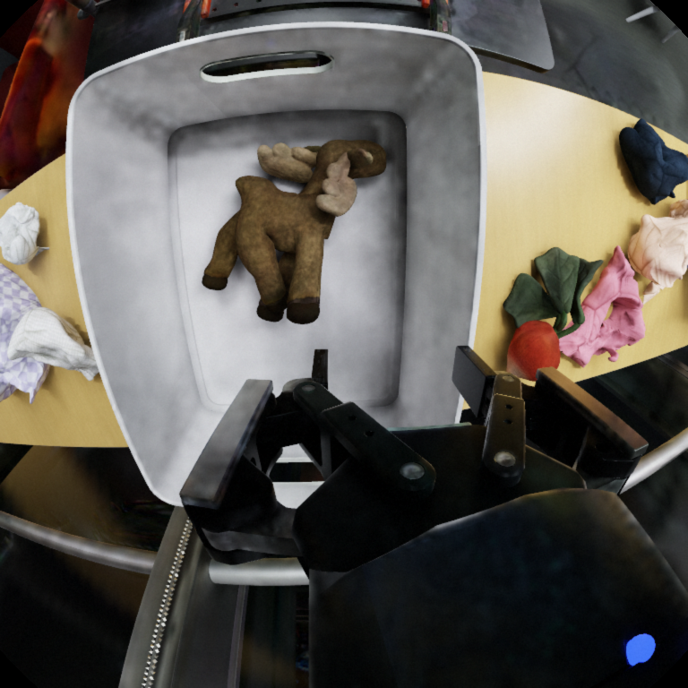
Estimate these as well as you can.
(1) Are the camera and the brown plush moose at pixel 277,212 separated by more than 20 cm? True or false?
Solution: true
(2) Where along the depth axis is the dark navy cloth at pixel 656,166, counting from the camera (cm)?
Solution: approx. 23.8 cm
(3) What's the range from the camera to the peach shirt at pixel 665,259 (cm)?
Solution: approx. 27.5 cm
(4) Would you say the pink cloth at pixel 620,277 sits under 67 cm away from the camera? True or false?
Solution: true
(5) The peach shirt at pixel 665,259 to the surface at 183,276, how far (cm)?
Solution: approx. 65.1 cm
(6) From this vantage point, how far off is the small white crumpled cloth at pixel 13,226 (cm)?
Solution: approx. 23.4 cm
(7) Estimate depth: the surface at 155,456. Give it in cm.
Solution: approx. 26.8 cm
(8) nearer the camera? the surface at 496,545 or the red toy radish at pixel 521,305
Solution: the surface at 496,545
